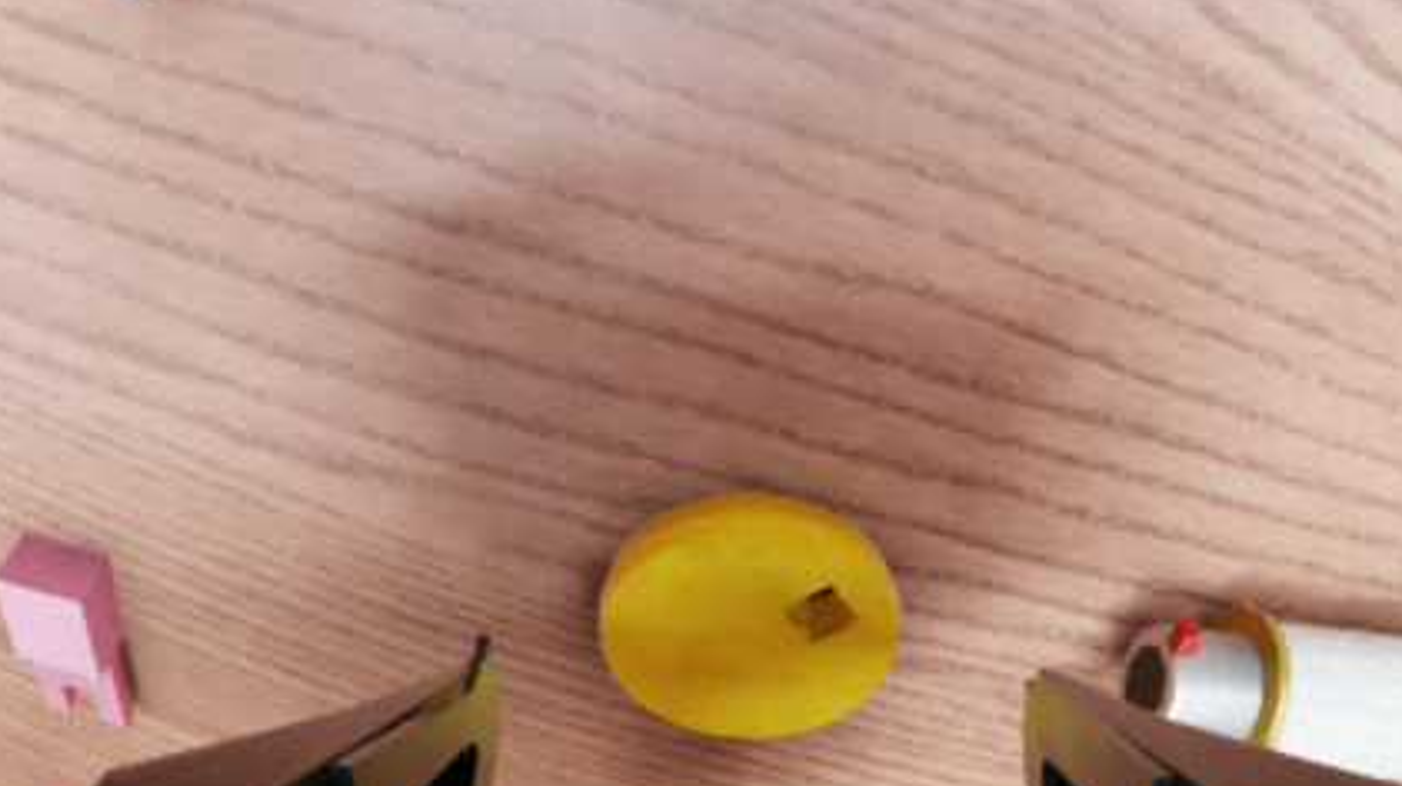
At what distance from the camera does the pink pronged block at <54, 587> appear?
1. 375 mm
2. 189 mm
2.
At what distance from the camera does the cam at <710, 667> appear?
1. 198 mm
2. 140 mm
1.
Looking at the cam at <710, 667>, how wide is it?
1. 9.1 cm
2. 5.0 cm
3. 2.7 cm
2.
